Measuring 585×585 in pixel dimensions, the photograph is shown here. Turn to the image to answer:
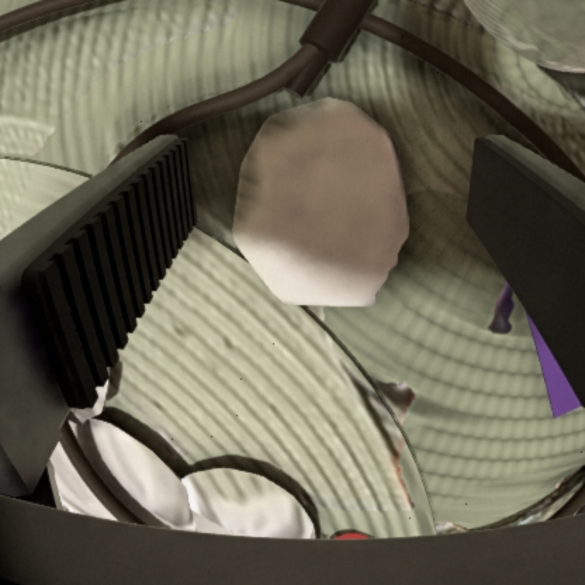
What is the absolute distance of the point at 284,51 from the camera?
0.120 metres

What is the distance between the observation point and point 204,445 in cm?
13.7

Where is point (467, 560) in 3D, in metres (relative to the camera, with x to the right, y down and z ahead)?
(0.008, 0.012, 0.018)

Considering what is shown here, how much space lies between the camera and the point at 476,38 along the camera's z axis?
11.5 centimetres

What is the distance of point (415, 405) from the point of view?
13.4 centimetres

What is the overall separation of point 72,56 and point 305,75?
0.076 meters

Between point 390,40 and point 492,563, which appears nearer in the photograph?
point 492,563

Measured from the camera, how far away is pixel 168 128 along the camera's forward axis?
0.373 feet

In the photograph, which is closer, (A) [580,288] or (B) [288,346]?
(A) [580,288]

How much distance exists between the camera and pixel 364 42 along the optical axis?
11.8 cm

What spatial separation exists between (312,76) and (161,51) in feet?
0.157

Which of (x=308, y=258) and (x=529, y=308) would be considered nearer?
(x=529, y=308)

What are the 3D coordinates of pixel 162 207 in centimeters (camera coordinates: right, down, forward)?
(-2.4, -1.5, 8.3)

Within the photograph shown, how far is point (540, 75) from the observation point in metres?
0.115

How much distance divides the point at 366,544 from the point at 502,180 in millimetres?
77

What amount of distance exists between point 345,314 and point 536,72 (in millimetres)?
93

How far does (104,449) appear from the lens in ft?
0.424

